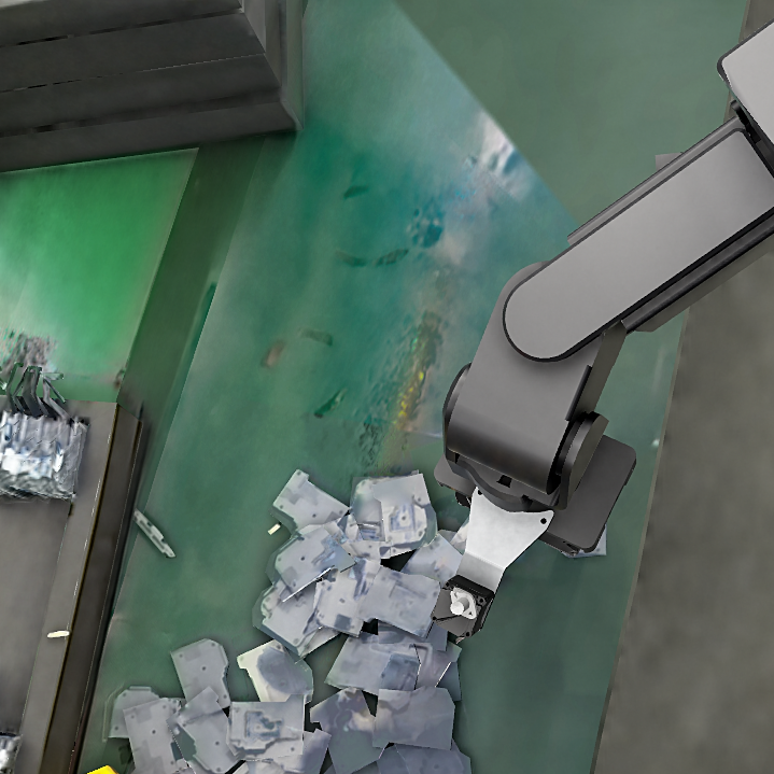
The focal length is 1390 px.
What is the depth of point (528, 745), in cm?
88.4
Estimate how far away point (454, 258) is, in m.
1.000
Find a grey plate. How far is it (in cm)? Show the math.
Pixel: (348, 756)
Edges: (331, 696), (365, 766)
Span in pixels = √((365 - 331)² + (766 - 696)²) = 78 px
Real span ≈ 5.1 cm
Depth = focal length × real span / span in pixels = 1390 × 5.1 / 78 = 90.9 cm
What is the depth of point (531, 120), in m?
1.030
